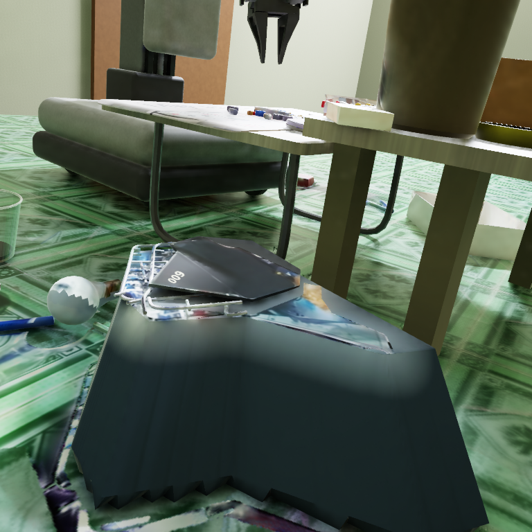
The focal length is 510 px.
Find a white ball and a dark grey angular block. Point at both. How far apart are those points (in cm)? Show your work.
White ball: pixel (83, 294), depth ≈ 58.3 cm
Dark grey angular block: pixel (339, 450), depth ≈ 40.1 cm
Gap across the image ≈ 28.8 cm
Depth gap = 58.3 - 40.1 = 18.2 cm
Total distance = √(gap across the image² + depth gap²) = √(28.8² + 18.2²) = 34.1 cm
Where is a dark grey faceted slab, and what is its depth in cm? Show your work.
Position in the image: (241, 264)
Opposite edges: (169, 259), (299, 278)
Size in the image = √((299 - 169)² + (278 - 259)²) = 131 px
Actual size ≈ 14.3 cm
Distance = focal length · actual size / size in the image = 510 · 14.3 / 131 = 55.7 cm
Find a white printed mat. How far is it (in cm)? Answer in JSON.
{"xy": [197, 113], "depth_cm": 79.2}
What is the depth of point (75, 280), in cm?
59.0
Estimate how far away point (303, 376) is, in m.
0.432
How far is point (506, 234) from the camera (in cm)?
108.9
